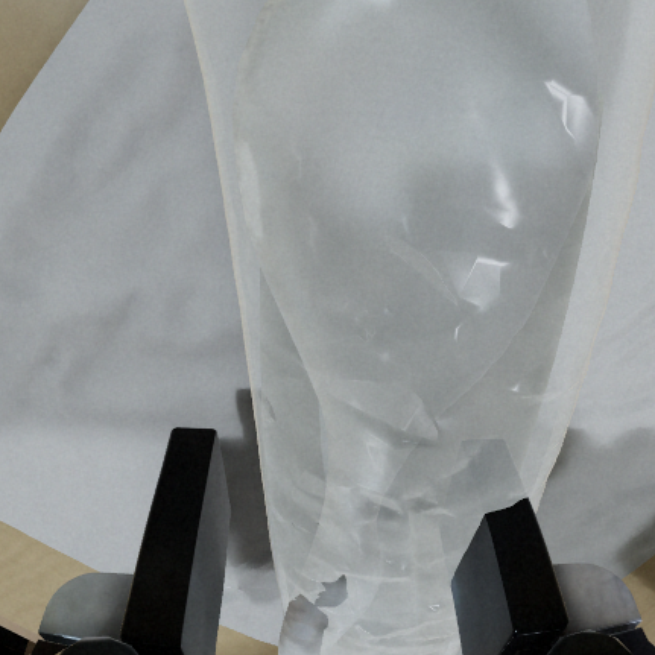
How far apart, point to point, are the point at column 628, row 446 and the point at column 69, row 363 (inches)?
Roughly 5.0 in.
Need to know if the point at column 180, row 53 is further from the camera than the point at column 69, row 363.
No.
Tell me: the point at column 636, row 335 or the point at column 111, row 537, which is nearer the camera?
The point at column 636, row 335, by the look of it.
